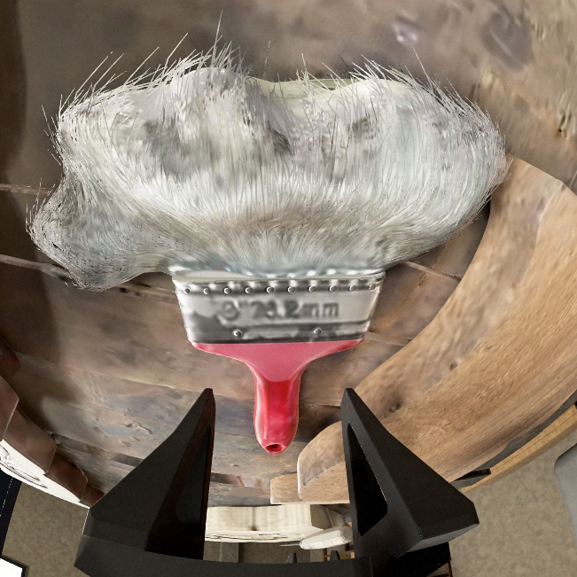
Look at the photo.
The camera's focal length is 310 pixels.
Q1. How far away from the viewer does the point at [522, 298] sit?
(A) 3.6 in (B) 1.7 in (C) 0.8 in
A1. (A) 3.6 in

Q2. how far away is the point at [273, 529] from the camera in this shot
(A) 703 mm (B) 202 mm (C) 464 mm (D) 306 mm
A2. (D) 306 mm

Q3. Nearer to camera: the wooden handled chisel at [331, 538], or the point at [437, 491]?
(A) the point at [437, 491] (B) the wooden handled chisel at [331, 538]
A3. (A) the point at [437, 491]

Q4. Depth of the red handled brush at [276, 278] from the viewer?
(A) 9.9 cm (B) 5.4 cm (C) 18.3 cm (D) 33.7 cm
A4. (A) 9.9 cm

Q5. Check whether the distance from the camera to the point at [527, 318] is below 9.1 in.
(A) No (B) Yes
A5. (B) Yes

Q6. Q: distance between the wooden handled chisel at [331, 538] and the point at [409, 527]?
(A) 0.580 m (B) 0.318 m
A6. (B) 0.318 m

